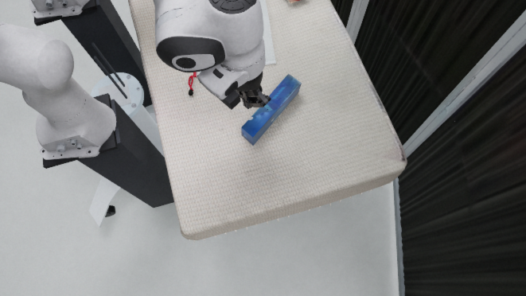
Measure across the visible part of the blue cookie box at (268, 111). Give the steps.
Actual size ≈ 20.2 cm
Endpoints: (245, 139), (296, 79)
Size in pixels = √((296 − 245)² + (139 − 79)²) = 79 px
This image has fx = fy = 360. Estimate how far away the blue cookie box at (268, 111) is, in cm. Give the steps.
Distance from the camera = focal length × actual size / size in pixels = 360 × 20.2 / 79 = 92.1 cm
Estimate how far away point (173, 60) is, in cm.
57.2
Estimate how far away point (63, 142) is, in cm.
92.0
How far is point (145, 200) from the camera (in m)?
1.501
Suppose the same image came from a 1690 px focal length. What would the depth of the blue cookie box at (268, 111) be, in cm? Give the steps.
Distance from the camera = focal length × actual size / size in pixels = 1690 × 20.2 / 79 = 432.1 cm
